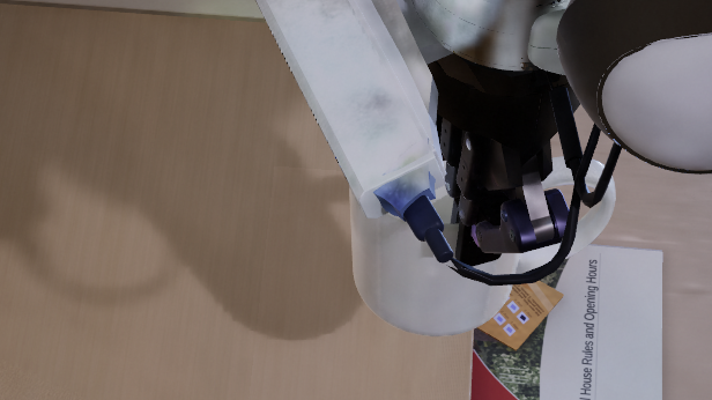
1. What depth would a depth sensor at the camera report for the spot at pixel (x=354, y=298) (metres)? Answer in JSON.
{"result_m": 1.59}
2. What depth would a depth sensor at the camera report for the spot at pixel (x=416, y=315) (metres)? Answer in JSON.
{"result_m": 1.36}
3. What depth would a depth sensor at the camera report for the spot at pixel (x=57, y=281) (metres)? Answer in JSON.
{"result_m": 1.59}
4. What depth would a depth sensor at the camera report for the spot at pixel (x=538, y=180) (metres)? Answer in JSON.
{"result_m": 1.22}
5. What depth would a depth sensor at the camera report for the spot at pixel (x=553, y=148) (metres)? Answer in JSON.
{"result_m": 1.72}
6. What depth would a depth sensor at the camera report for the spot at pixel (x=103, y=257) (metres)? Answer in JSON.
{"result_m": 1.60}
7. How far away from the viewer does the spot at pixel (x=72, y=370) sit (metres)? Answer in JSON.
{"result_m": 1.54}
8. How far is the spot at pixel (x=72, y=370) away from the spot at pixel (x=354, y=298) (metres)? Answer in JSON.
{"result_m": 0.17}
